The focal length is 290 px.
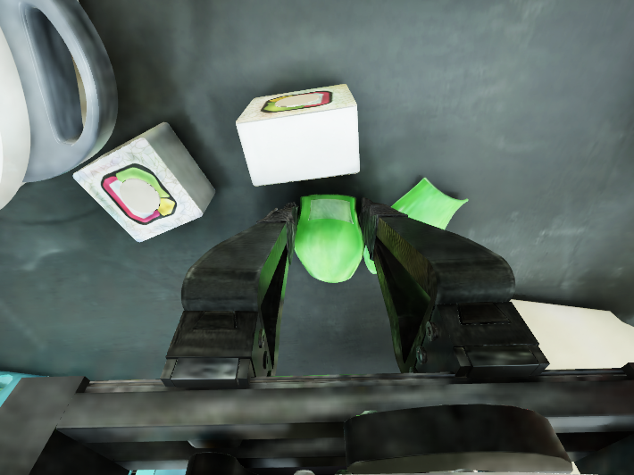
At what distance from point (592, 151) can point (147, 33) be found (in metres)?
0.188

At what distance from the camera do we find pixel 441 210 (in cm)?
14.0

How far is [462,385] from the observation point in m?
0.062

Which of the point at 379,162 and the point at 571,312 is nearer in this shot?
the point at 379,162

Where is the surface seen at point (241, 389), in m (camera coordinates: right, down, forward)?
(-0.016, 0.032, 0.061)

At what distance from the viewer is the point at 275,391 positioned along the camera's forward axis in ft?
0.200

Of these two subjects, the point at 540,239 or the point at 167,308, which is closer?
the point at 540,239

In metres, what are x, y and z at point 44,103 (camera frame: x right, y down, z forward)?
(-0.069, -0.034, 0.074)

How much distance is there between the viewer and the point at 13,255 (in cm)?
16.5

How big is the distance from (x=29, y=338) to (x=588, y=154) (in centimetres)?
36.0

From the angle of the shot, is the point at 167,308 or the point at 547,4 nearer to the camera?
the point at 547,4

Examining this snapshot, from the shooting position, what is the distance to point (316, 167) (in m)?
0.097

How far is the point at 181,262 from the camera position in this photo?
0.556 feet

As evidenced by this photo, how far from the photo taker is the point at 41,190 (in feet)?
0.463

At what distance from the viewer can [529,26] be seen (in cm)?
10.7

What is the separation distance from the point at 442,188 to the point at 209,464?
0.451 ft

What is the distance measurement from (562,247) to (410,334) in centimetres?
12.2

